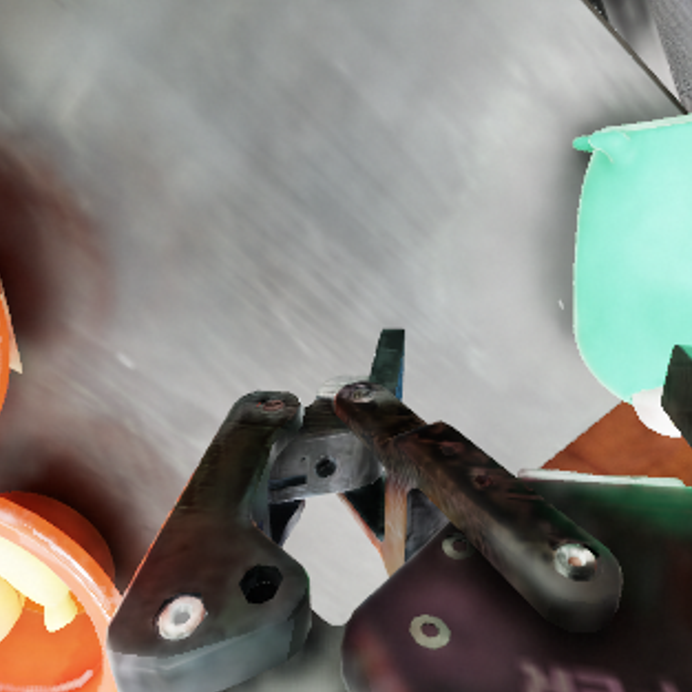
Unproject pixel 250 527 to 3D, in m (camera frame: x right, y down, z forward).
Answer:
(-0.013, 0.026, 0.082)

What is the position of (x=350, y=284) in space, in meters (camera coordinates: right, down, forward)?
(0.004, -0.032, 0.249)

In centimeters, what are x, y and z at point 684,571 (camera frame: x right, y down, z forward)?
(5.0, 3.3, 7.3)

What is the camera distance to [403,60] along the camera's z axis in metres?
0.204

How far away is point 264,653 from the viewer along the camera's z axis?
70 millimetres

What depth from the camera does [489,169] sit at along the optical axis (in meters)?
0.214

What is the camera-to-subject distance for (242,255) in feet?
0.833

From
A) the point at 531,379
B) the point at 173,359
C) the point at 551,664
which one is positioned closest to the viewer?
the point at 551,664

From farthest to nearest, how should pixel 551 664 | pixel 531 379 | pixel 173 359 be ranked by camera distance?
1. pixel 173 359
2. pixel 531 379
3. pixel 551 664

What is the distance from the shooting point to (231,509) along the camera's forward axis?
0.280 feet

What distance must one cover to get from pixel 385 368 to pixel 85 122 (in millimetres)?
200

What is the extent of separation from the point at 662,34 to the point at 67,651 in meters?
1.048

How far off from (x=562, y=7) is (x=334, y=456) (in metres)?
0.194

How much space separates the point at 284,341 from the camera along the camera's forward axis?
0.880 feet

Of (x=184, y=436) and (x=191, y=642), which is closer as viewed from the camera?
(x=191, y=642)

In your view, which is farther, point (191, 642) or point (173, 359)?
point (173, 359)

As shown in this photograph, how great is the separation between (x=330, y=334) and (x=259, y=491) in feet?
0.565

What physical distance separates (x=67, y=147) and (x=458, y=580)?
258 millimetres

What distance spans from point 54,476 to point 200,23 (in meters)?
0.260

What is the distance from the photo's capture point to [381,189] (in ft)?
0.745

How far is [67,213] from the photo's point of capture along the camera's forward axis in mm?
263

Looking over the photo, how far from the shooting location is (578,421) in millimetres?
254

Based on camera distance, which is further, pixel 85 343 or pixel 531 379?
pixel 85 343
